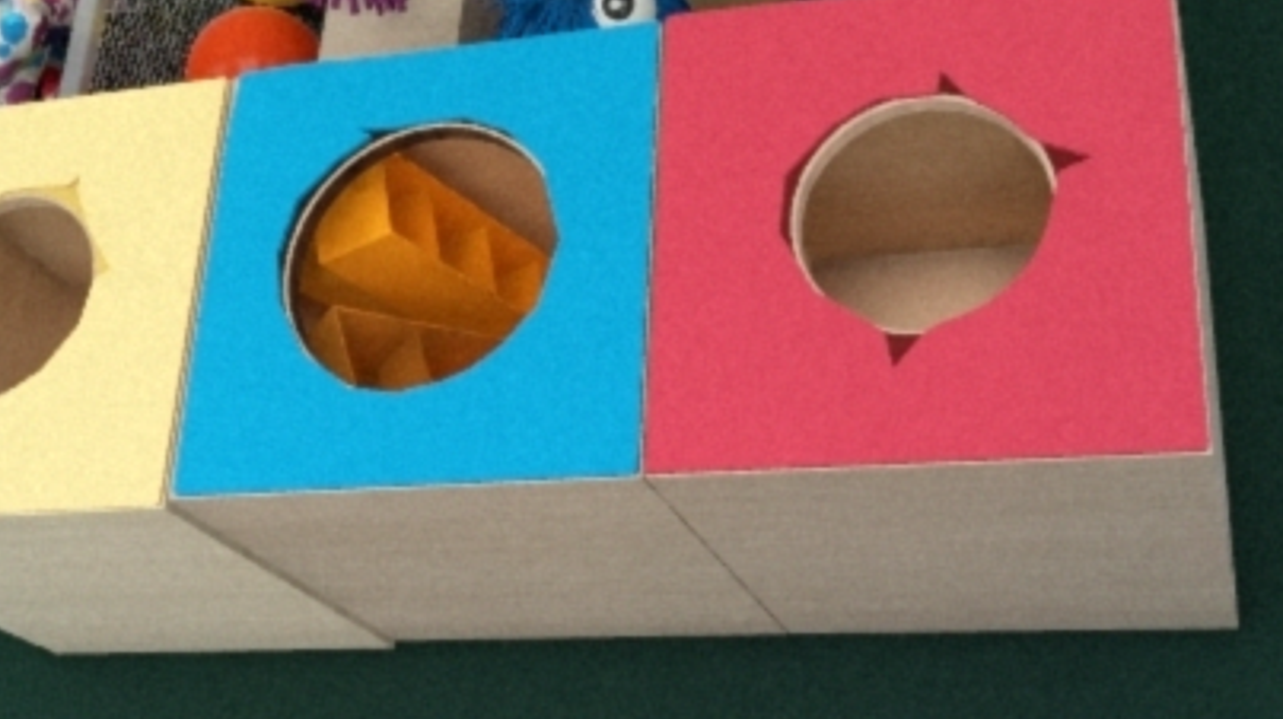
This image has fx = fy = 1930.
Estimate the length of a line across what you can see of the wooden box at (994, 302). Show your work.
Physical size ≈ 12.8 cm
Edges: (653, 332), (1209, 284)
Size in the image = √((1209 − 653)² + (332 − 284)²) = 558 px
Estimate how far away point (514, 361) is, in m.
0.481
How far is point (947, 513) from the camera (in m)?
0.465
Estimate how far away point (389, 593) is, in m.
0.572
